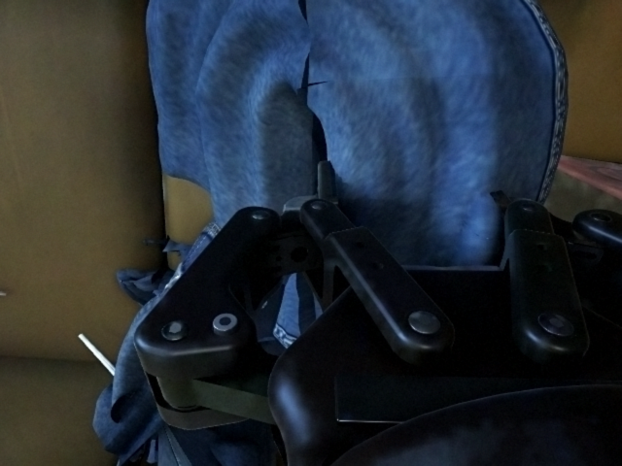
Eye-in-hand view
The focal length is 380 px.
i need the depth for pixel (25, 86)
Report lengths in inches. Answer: Roughly 12.7 inches from the viewpoint.
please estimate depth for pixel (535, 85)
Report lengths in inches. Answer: It's roughly 5.2 inches from the lens.
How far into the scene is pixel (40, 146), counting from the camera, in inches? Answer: Estimated at 13.5 inches.
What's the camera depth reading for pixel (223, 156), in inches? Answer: Roughly 8.0 inches from the viewpoint.
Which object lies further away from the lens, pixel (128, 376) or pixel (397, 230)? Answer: Pixel (128, 376), it's more distant.
